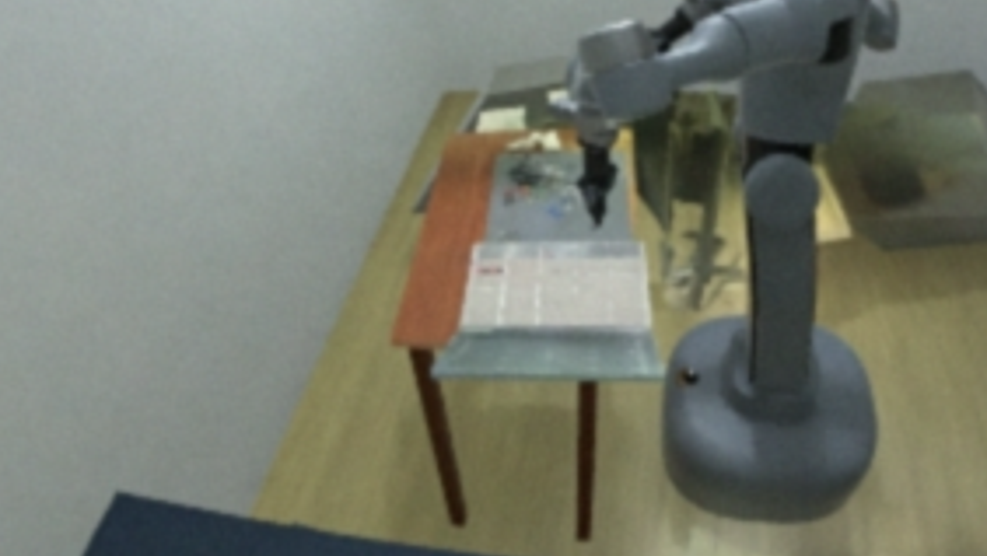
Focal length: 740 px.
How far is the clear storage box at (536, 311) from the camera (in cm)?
128.8
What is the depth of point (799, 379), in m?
1.491
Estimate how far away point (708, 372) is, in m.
1.722
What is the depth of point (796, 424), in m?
1.555
